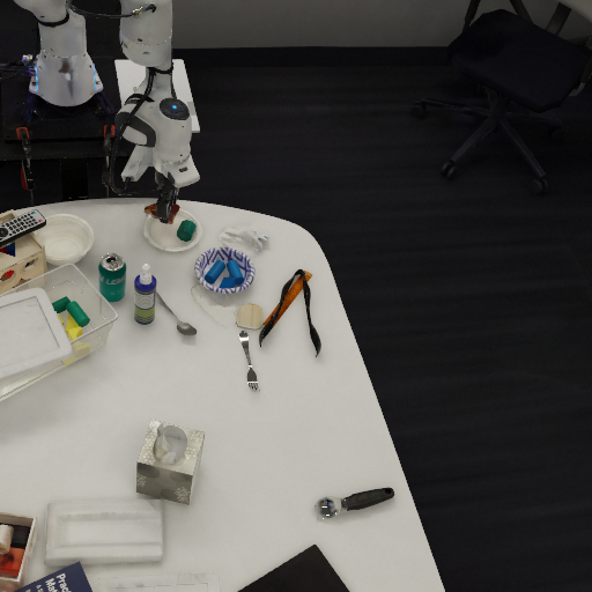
how far away is the green soda can at (112, 289) from the camera in this shot
In feet, please. Digits only.

7.1

how far away is the spray bottle at (141, 293) from the camera in this shot
In feet, please. Digits only.

6.9

how far away is the chair at (511, 68) from the camera in this shot
In feet, please. Digits only.

11.6

how far away is the white tray at (72, 539) from the camera in this shot
In feet, please. Digits only.

6.0

how far away is the grey patterned tissue box at (161, 450) from the camera in this shot
In feet, please. Digits only.

6.0

